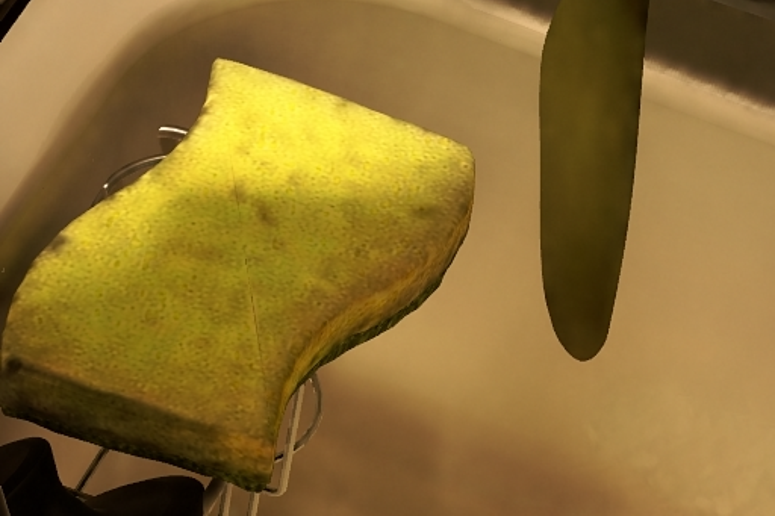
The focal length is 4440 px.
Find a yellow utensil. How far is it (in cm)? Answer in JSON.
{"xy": [582, 245], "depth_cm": 88.9}
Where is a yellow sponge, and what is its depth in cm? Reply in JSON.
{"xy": [244, 292], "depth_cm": 104.1}
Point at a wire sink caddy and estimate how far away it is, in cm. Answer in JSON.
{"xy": [288, 456], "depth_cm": 109.5}
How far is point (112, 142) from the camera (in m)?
1.09
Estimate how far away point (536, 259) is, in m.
1.15
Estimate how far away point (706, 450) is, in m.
1.16
